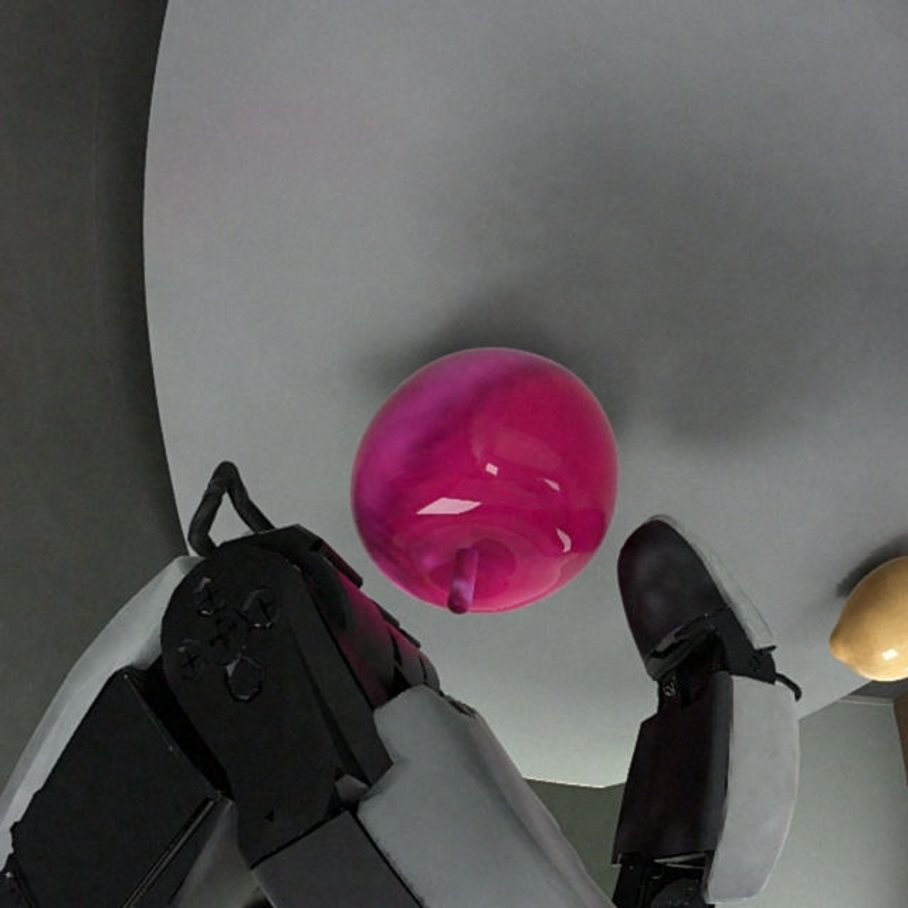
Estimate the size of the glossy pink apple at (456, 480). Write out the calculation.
True size ≈ 7.1 cm
Edges: (350, 480), (618, 480)
Apparent size = 618 - 350 = 268 px
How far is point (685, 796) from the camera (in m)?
0.064
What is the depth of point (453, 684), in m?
0.349
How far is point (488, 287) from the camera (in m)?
0.138
